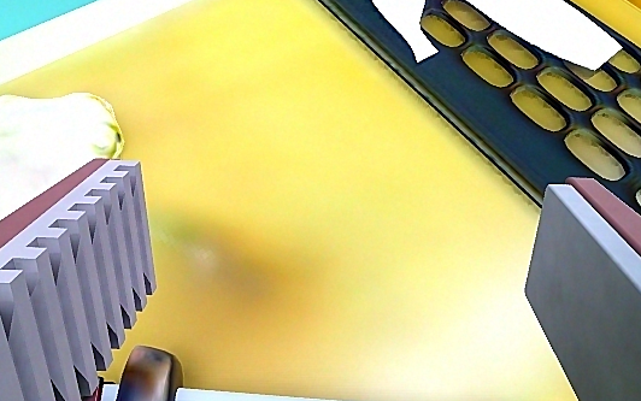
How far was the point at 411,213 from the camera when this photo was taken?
0.857 feet

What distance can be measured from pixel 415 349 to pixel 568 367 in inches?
6.71

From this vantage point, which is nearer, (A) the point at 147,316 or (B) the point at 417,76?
(A) the point at 147,316

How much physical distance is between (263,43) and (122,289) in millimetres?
275

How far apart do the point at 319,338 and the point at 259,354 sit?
0.03 metres

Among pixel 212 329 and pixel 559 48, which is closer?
pixel 212 329

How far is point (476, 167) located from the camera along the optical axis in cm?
27.5

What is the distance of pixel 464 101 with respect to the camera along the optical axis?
0.957 feet

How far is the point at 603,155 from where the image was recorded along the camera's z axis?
27.7cm

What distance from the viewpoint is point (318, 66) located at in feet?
1.03

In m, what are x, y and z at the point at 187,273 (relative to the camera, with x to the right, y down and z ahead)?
(-0.060, 0.034, 0.247)

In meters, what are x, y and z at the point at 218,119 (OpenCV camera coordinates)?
(-0.054, -0.043, 0.294)

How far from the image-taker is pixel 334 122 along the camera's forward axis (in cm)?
29.2

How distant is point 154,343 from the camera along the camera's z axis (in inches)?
9.10

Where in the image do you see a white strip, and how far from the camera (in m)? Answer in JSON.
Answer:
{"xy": [531, 12], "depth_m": 0.323}

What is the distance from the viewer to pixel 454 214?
260mm

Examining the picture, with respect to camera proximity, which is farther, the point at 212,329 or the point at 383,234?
the point at 383,234

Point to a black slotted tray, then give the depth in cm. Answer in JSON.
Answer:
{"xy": [519, 152], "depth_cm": 27.3}

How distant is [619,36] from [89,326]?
13.63 inches
